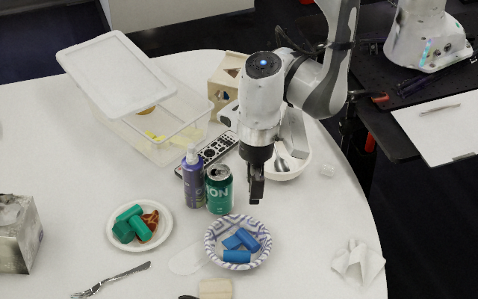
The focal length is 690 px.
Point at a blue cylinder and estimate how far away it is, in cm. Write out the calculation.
Pixel: (245, 234)
Opposite edges: (237, 230), (257, 251)
Span in the image = √((257 - 237)² + (251 - 230)²) = 29 px
Real span ≈ 6.6 cm
Distance = focal length · real span / span in the image = 690 · 6.6 / 29 = 157.0 cm
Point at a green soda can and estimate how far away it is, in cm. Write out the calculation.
Pixel: (219, 173)
Opposite edges: (218, 162), (218, 215)
Span in the image = 215 - 162 = 53 px
Real span ≈ 12.6 cm
Distance = focal length · real span / span in the image = 690 · 12.6 / 53 = 164.0 cm
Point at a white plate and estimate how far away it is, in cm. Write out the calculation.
Pixel: (158, 237)
Opposite edges: (107, 236), (171, 215)
Span in the image = √((171 - 107)² + (236 - 215)²) = 67 px
Real span ≈ 15.2 cm
Distance = focal length · real span / span in the image = 690 · 15.2 / 67 = 156.5 cm
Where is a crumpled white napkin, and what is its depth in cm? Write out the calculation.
Pixel: (346, 260)
Opposite edges: (339, 249), (374, 277)
Span in the image = √((374 - 339)² + (277 - 249)²) = 45 px
Real span ≈ 9.9 cm
Distance = focal length · real span / span in the image = 690 · 9.9 / 45 = 151.8 cm
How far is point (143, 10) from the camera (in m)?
3.197
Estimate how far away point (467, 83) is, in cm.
173.6
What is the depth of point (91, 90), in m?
1.766
